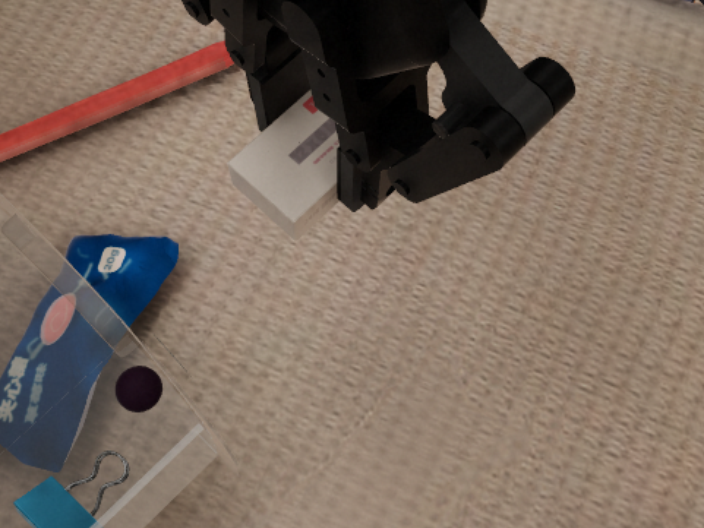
Q1. Give an estimate of the distance between the binder clip located at column 44, row 499 and the surface at column 406, row 163. Give it in centimetres. Format: JSON
A1. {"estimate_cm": 20.5}

Q2. Under 20 cm from the camera, the binder clip located at column 44, row 499? Format: JSON
A2. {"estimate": false}

Q3. Work out how far the surface at column 548, row 486 is from the camera's viewpoint. Give it in centimetres. Format: JSON
A3. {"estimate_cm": 40.6}

Q4. Between the surface at column 596, row 103 and the red stick located at column 46, row 130, what's the distance (centimetres)? Format: JSON
A4. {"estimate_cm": 29.7}

